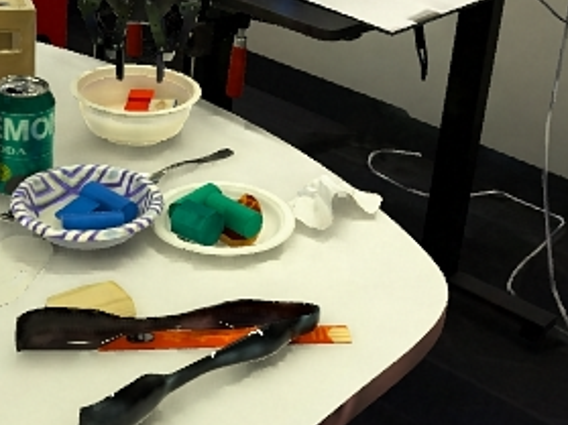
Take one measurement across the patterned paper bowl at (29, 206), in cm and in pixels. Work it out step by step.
Actual span ≈ 14.7 cm
Edges: (10, 207), (162, 207)
Span in pixels = 162 − 10 = 152 px
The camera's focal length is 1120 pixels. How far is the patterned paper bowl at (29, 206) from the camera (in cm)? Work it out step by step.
Distance from the camera = focal length × actual span ÷ span in pixels = 1120 × 14.7 ÷ 152 = 108.3 cm
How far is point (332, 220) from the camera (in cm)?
118.7
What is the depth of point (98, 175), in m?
1.196
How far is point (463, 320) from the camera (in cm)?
244.7
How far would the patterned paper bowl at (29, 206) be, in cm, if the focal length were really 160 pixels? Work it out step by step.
Distance from the camera = focal length × actual span ÷ span in pixels = 160 × 14.7 ÷ 152 = 15.5 cm
